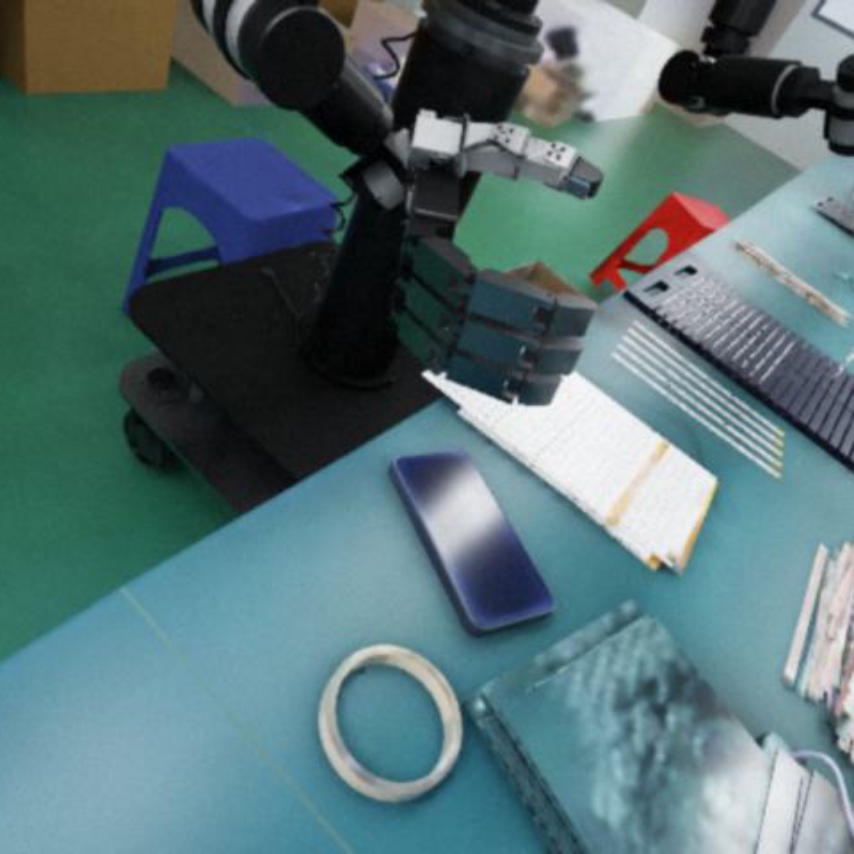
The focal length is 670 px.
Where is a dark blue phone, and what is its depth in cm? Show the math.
Position in the image: (442, 483)
Opposite edges: (428, 454), (515, 627)
Span in the image = √((515 - 428)² + (627 - 454)²) = 194 px
Physical span ≈ 15.9 cm
Depth = focal length · physical span / span in the image = 670 · 15.9 / 194 = 54.9 cm
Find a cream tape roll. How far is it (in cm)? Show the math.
Position in the image: (376, 655)
Opposite edges: (336, 669), (443, 777)
Span in the image = √((443 - 336)² + (777 - 669)²) = 152 px
Physical span ≈ 8.7 cm
Depth = focal length · physical span / span in the image = 670 · 8.7 / 152 = 38.3 cm
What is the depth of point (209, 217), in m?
1.378
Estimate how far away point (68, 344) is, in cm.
151.6
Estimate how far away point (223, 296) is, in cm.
118.4
